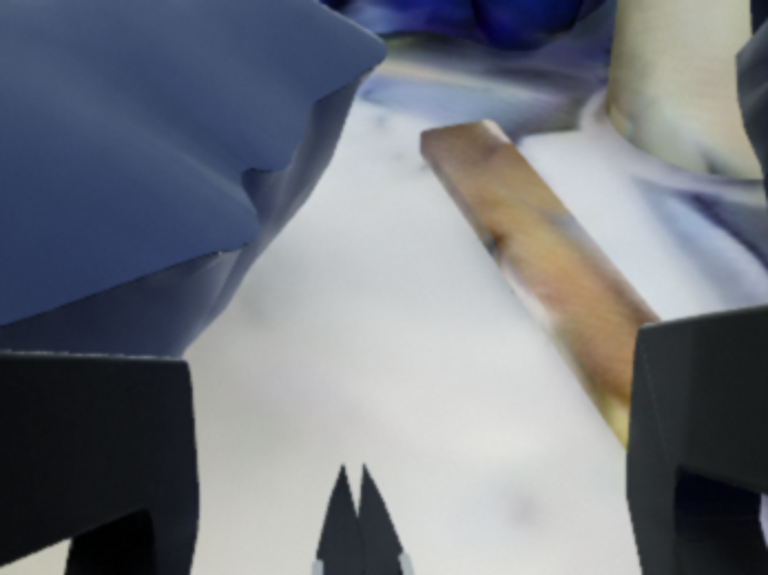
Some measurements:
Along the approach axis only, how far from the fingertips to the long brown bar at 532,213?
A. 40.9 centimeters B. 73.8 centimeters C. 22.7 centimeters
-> C.
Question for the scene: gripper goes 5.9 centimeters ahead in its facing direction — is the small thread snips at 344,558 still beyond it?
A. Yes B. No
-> A.
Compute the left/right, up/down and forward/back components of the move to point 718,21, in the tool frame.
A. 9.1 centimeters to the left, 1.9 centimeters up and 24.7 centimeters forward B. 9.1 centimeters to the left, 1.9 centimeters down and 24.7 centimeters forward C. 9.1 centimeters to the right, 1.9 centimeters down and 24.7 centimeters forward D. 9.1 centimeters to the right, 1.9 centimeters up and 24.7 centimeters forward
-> D.
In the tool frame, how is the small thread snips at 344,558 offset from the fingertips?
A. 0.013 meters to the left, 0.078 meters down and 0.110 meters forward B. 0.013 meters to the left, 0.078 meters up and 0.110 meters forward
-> A.
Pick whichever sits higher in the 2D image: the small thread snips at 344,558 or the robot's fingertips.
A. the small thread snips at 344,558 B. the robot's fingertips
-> B.
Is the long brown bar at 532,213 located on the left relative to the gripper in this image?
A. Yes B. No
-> B.
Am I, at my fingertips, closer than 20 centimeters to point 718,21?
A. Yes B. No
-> B.
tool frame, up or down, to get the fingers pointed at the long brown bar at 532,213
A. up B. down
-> B.
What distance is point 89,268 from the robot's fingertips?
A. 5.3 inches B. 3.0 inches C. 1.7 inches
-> B.
